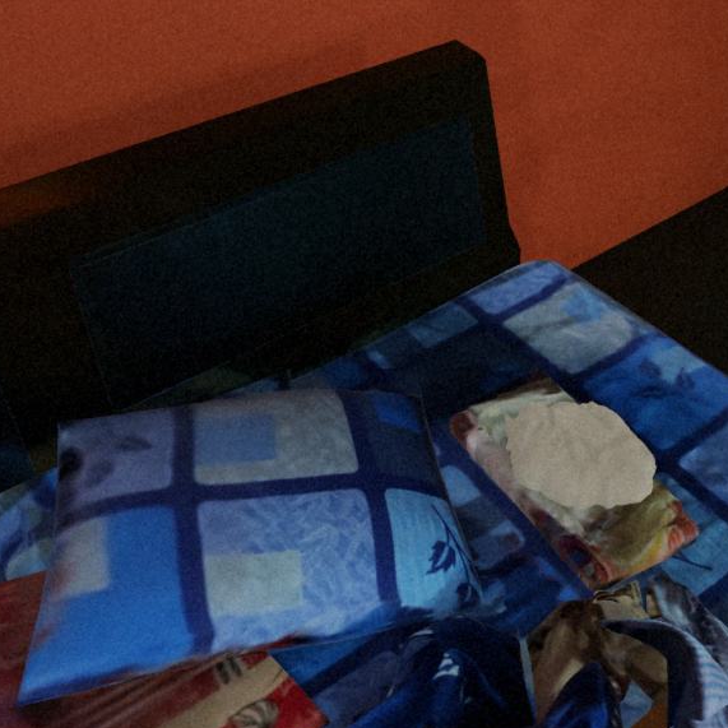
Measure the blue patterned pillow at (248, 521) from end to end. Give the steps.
True size ≈ 51.3 cm
Edge pixels: (48, 562), (444, 482)
Apparent size = √((444 - 48)² + (562 - 482)²) = 404 px
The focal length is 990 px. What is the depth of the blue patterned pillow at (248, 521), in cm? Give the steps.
Depth = focal length × true size / apparent size = 990 × 51.3 / 404 = 125.7 cm
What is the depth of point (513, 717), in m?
1.142
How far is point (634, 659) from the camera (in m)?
1.179
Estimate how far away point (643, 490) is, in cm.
133.7
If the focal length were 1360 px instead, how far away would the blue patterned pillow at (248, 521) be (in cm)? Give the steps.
Depth = focal length × true size / apparent size = 1360 × 51.3 / 404 = 172.7 cm
